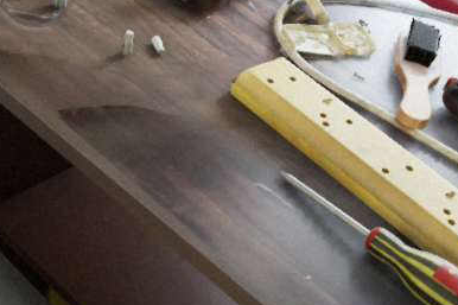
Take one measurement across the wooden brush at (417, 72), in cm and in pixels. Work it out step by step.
Real size: about 4.9 cm
Edges: (395, 72), (441, 74)
Size in the image = sqrt((441 - 395)^2 + (74 - 72)^2) = 46 px
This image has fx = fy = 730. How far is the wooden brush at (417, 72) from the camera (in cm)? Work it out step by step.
Depth = focal length * real size / size in the image = 730 * 4.9 / 46 = 77.8 cm
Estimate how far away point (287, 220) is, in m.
0.559
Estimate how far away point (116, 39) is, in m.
0.678
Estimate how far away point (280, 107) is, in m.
0.628
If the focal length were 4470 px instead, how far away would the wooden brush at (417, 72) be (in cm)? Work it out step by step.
Depth = focal length * real size / size in the image = 4470 * 4.9 / 46 = 476.2 cm
